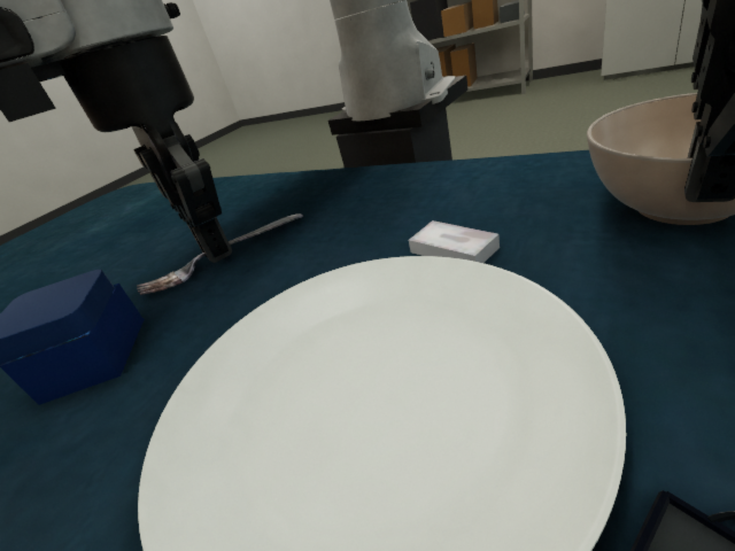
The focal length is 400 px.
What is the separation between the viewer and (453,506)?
0.478 feet

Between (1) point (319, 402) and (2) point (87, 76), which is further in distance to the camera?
(2) point (87, 76)

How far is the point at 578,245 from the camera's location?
10.40 inches

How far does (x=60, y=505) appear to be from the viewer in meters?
0.19

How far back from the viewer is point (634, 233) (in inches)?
10.24

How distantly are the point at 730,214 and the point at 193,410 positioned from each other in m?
0.31

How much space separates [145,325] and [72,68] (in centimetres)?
18.0

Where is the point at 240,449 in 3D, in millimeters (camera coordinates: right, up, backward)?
(-59, -81, -188)

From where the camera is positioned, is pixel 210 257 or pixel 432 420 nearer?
pixel 432 420

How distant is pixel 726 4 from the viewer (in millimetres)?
145

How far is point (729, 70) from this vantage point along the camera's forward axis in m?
0.16

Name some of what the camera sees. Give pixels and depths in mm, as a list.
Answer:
- blue box (52, 359): 247 mm
- silver fork (183, 273): 362 mm

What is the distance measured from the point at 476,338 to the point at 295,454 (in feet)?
0.35

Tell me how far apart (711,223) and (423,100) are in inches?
17.90

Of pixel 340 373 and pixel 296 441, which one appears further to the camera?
pixel 340 373

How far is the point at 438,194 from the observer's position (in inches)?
15.03

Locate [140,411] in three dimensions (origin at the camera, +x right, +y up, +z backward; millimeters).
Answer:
(-131, -78, -232)

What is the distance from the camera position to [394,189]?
1.368 ft
